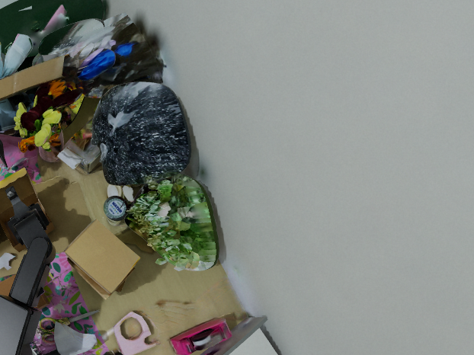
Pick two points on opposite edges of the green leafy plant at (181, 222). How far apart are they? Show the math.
Real span: about 25.3 cm
Opposite edges: (124, 222), (215, 222)
Apparent span = 215 - 124 = 91 px
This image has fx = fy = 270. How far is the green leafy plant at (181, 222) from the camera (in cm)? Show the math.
Distance from the camera = focal length * real span / apparent span = 270 * 25.3 / 91 = 75.1 cm
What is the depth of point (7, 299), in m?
0.41
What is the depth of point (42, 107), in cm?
62.9
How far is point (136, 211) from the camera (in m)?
0.68
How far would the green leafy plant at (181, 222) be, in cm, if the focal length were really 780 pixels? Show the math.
Distance from the camera = focal length * real span / apparent span = 780 * 25.3 / 91 = 216.9 cm
